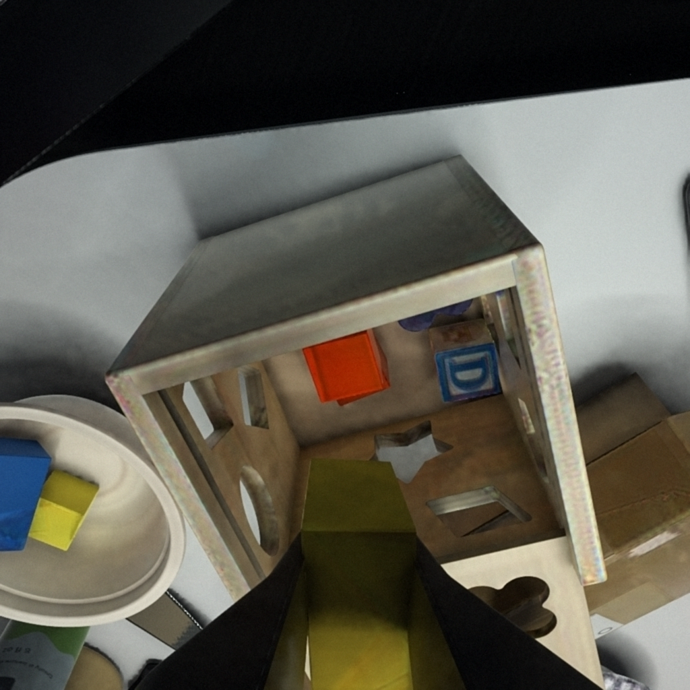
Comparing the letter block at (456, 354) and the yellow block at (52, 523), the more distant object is the yellow block.
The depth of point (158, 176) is 30 centimeters.
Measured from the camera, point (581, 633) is 26 centimeters away.
